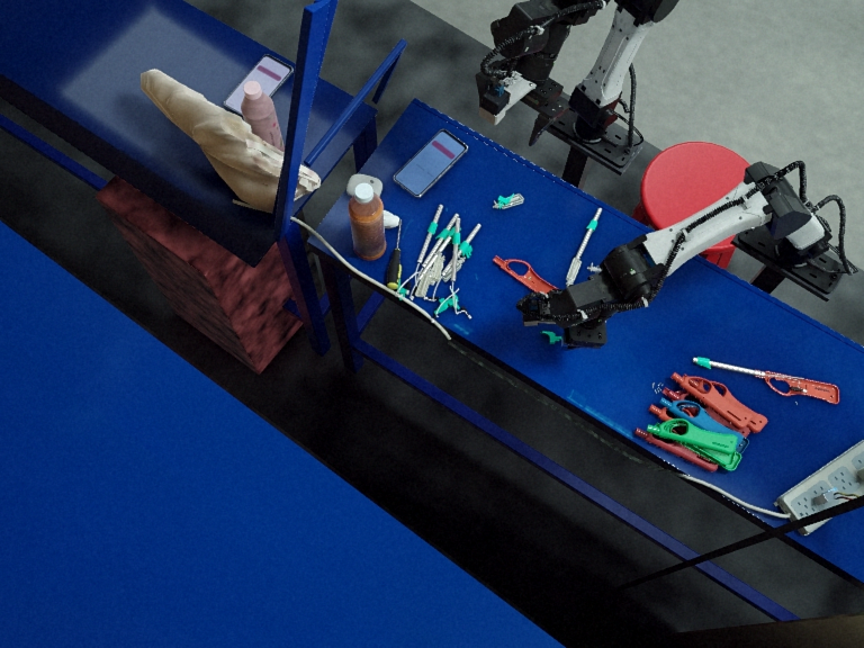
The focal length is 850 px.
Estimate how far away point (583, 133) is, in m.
1.698
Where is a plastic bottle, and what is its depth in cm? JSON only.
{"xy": [369, 242], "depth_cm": 155.7}
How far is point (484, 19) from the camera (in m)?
2.789
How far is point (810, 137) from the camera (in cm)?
264.2
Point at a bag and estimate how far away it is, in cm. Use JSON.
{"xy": [219, 137], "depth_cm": 154.5}
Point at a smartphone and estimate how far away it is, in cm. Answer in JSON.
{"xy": [448, 155], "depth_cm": 170.9}
